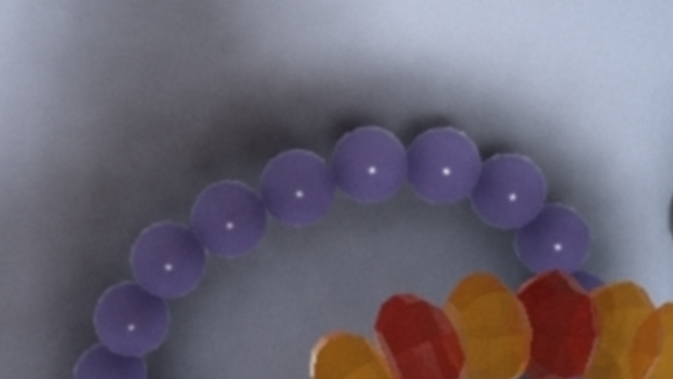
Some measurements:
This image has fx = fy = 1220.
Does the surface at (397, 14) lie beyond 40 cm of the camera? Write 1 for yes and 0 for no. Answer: 0
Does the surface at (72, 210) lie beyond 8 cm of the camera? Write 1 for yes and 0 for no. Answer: 1
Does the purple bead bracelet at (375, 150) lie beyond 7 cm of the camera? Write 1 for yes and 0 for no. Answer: 1
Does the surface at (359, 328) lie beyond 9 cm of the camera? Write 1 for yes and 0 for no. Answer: 1
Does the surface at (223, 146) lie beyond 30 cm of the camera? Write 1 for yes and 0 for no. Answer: 0
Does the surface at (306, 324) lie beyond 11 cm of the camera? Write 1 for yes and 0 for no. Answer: 1
